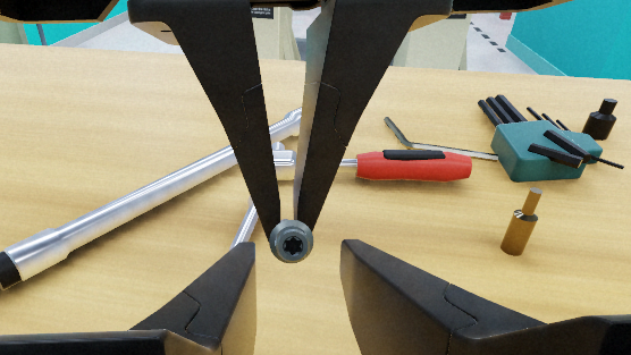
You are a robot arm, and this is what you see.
Prompt: Relative to the gripper, how far over to the left or right is the black socket adapter? Report lengths in inches. Count right as positive.
Response: +11.0

Prompt: Should you shift left or right to be lined up with the teal allen key holder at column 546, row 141?
Response: right

Prompt: Tell me how much farther the gripper must advance to line up with the small brown socket at column 512, row 236. Report lengths in inches.
Response: 4.4

Prompt: what is distance of the black socket adapter to the camera
Report lengths in inches.
Response: 14.1

Prompt: lateral offset of the small brown socket at column 512, row 236 from the gripper fingers? Report lengths in inches. Count right as positive.
Response: +5.2

Prompt: Give me the fingertip distance to point column 400, row 220. Report lengths in inches.
Response: 6.9

